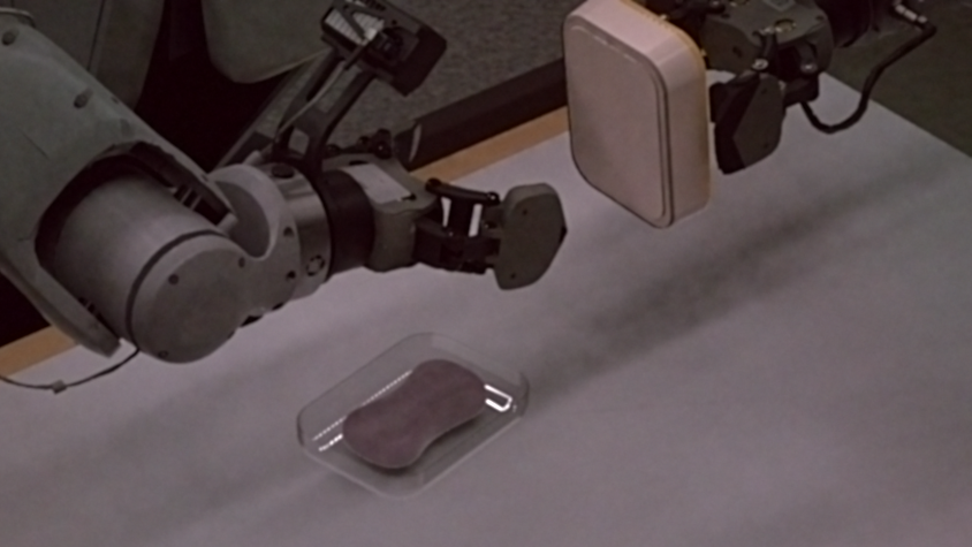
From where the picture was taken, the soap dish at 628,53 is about 5.9 ft away.
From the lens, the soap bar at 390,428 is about 6.1 ft away.
